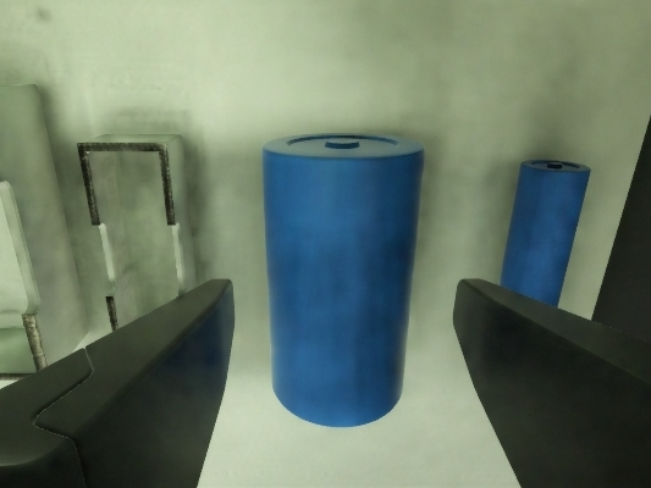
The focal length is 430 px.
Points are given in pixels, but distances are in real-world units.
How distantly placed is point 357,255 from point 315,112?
40 mm

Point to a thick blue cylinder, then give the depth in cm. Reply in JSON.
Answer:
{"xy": [356, 326], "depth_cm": 8.4}

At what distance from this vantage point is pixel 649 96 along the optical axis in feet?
0.339

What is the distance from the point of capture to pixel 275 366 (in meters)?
0.097

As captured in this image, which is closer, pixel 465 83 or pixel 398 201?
pixel 398 201

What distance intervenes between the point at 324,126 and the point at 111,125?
5.0cm

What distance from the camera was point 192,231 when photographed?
0.357 feet

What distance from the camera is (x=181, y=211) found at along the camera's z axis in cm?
9.9

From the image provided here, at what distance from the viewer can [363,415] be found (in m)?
0.093

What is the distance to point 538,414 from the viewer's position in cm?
6.2

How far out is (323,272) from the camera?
3.14 inches

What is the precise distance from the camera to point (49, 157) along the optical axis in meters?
0.099

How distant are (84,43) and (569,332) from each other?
10.7 centimetres

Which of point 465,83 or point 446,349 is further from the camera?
point 446,349

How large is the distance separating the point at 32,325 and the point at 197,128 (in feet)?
0.191

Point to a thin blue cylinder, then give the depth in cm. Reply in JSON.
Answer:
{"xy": [546, 228], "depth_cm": 9.9}

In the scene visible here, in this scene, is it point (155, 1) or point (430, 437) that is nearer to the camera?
point (155, 1)

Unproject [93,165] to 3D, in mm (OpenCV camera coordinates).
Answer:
(-50, -17, 91)

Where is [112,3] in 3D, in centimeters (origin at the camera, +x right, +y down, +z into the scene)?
(-4.5, -5.1, 8.9)
